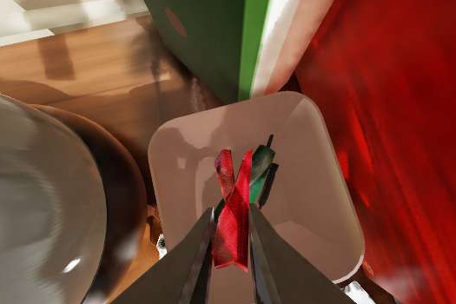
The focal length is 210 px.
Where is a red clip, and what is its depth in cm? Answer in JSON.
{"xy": [231, 247], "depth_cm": 10.1}
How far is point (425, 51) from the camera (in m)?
0.07
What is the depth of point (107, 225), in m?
0.12
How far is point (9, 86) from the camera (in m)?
0.19
